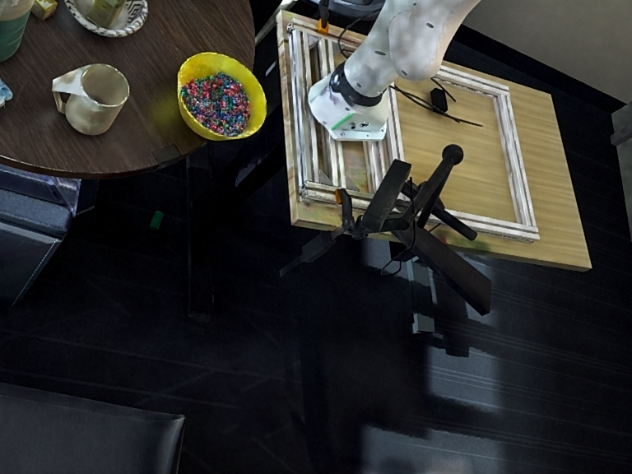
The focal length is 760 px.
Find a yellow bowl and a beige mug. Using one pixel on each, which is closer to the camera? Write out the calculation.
Yellow bowl: pixel (236, 70), depth ~ 143.0 cm
Beige mug: pixel (92, 108), depth ~ 120.6 cm
Depths: 120.6 < 143.0
Closer: beige mug
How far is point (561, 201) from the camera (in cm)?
229.6
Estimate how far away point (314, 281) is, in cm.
268.9
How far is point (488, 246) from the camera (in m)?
2.055
